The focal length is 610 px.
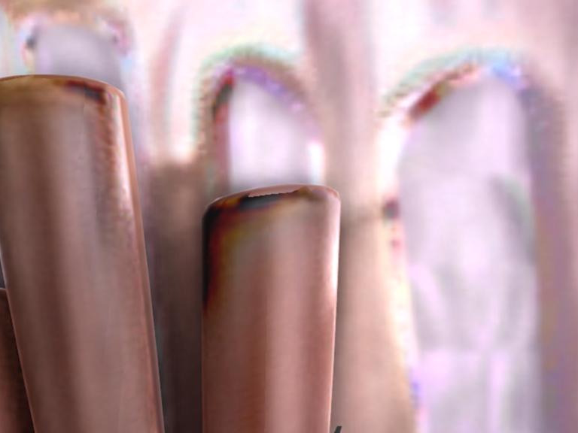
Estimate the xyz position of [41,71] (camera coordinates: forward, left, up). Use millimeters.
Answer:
(102, 42, 24)

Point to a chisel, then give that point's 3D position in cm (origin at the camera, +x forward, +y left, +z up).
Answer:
(277,386), at (8.6, 0.2, -2.4)

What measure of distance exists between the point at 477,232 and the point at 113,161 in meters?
0.06

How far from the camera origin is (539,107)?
0.09m

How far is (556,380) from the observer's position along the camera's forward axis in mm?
94

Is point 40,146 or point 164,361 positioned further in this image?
point 164,361

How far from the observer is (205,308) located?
82 millimetres

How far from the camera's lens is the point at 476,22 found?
90mm

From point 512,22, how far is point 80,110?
6.4cm

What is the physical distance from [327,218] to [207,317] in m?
0.02

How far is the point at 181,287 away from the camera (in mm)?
103

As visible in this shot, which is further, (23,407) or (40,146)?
(23,407)

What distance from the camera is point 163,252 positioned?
0.337ft

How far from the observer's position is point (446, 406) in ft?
0.32

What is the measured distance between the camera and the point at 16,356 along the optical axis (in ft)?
0.34

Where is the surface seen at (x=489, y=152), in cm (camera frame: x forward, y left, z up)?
(9.2, -3.0, 1.0)
